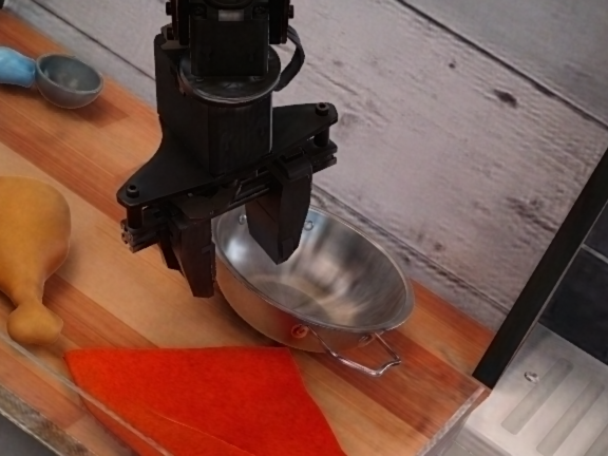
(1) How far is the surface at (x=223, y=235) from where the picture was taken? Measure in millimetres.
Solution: 706 mm.
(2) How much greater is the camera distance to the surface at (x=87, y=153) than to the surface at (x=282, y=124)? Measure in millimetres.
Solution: 121 mm.
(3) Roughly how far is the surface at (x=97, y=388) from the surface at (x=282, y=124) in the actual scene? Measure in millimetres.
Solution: 130 mm.
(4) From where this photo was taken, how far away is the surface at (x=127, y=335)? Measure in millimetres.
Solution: 644 mm.
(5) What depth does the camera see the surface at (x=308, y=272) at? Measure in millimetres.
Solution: 733 mm.
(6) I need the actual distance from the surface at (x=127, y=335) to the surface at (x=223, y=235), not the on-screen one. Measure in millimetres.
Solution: 82 mm.
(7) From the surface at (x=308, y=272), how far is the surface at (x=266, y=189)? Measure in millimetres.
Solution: 102 mm.
